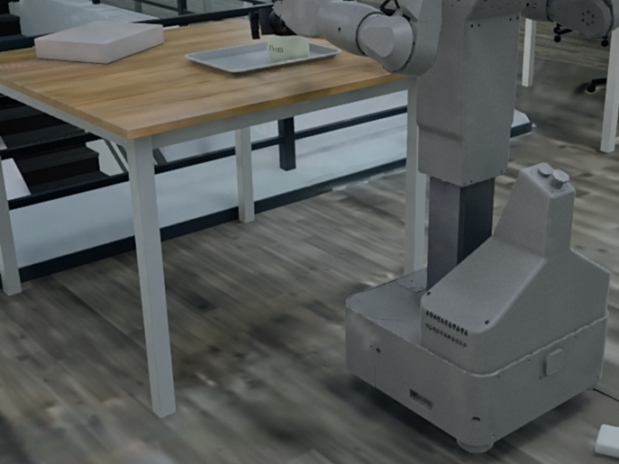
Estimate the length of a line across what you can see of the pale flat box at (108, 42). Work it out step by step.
Physical span ≈ 39.2 cm
Edge pixels: (35, 42), (163, 42)
Apparent span = 163 - 35 = 128 px
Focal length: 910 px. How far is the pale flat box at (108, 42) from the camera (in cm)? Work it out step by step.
Distance from the camera = focal length * physical span / apparent span = 910 * 39.2 / 128 = 278.7 cm
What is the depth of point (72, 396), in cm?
240.2
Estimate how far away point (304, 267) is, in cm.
313.8
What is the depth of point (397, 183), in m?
3.917
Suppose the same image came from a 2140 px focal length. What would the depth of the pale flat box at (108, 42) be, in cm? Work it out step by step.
Distance from the camera = focal length * physical span / apparent span = 2140 * 39.2 / 128 = 655.4 cm
